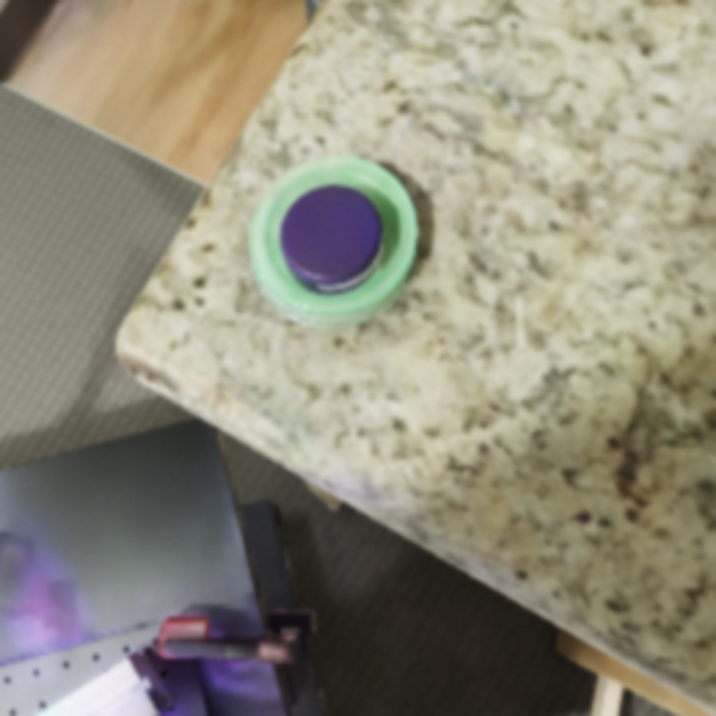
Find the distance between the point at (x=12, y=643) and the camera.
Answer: approximately 42.3 centimetres
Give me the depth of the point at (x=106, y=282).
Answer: approximately 134.8 centimetres
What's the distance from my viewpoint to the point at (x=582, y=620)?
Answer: approximately 22.4 centimetres
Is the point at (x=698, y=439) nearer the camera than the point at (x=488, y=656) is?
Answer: yes
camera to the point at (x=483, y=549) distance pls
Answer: approximately 23.1 centimetres
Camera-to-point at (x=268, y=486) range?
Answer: approximately 119.1 centimetres
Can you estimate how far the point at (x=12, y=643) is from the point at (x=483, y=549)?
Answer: approximately 41.6 centimetres
